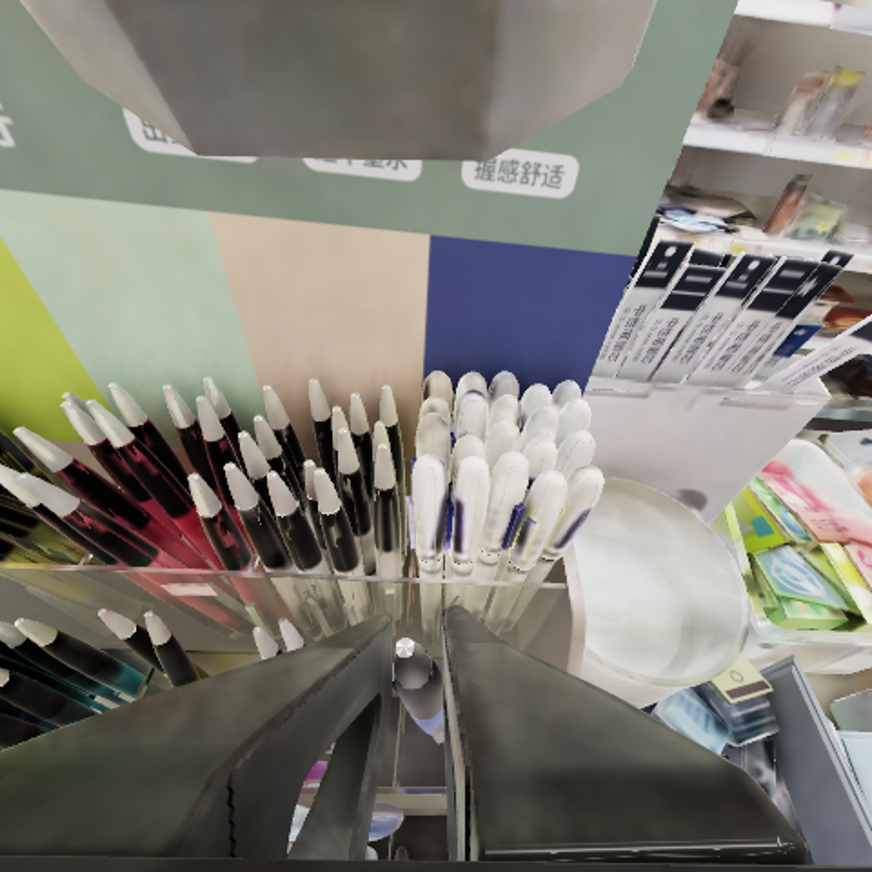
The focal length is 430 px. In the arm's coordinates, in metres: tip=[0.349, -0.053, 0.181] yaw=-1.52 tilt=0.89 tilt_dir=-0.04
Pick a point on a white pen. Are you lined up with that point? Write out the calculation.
White pen: at (469, 507)
Spot straight below the gripper: (404, 771)
Gap right in the picture: about 0.013 m
Gap up in the picture: about 0.042 m
Picture right, in the arm's axes = (cos(yaw), sin(yaw)) = (cos(-1.52), sin(-1.52)) = (0.051, -0.999)
Picture up, in the arm's axes = (-sin(yaw), cos(yaw)) = (0.999, 0.051)
Move = gap right * picture right + gap up * picture up = 0.013 * (0.051, -0.999) + 0.042 * (0.999, 0.051) = (0.043, -0.011) m
New position = tip + move = (0.349, -0.053) + (0.043, -0.011) = (0.392, -0.064) m
Length of the move = sqrt(0.043^2 + (-0.011)^2) = 0.044 m
Lined up (within 0.02 m)? 0.044 >= 0.02, so no
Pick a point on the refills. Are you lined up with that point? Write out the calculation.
Refills: at (760, 295)
Spot straight below the gripper: (404, 771)
Gap right in the picture: about 0.204 m
Gap up in the picture: about 0.218 m
Picture right, in the arm's axes = (cos(yaw), sin(yaw)) = (cos(-1.52), sin(-1.52)) = (0.051, -0.999)
Picture up, in the arm's axes = (-sin(yaw), cos(yaw)) = (0.999, 0.051)
Move = gap right * picture right + gap up * picture up = 0.204 * (0.051, -0.999) + 0.218 * (0.999, 0.051) = (0.228, -0.193) m
New position = tip + move = (0.349, -0.053) + (0.228, -0.193) = (0.577, -0.246) m
Length of the move = sqrt(0.228^2 + (-0.193)^2) = 0.299 m
Lined up (within 0.02 m)? 0.299 >= 0.02, so no
